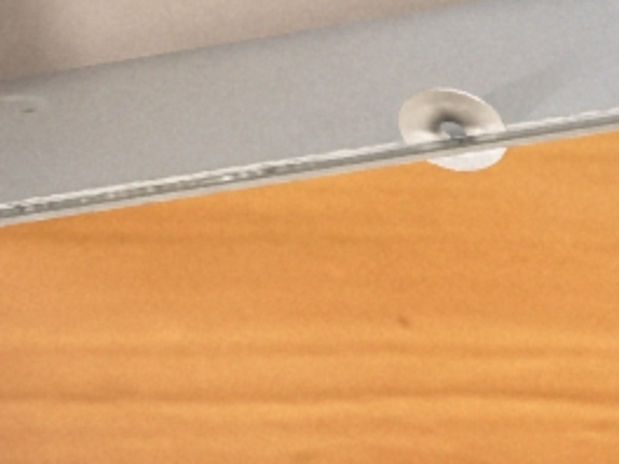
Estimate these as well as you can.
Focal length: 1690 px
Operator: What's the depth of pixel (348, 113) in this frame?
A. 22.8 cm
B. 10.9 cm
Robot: A
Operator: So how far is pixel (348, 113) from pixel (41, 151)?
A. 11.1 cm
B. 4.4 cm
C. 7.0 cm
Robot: B
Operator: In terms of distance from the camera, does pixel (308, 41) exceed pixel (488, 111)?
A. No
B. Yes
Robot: B
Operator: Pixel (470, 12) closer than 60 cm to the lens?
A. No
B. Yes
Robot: B
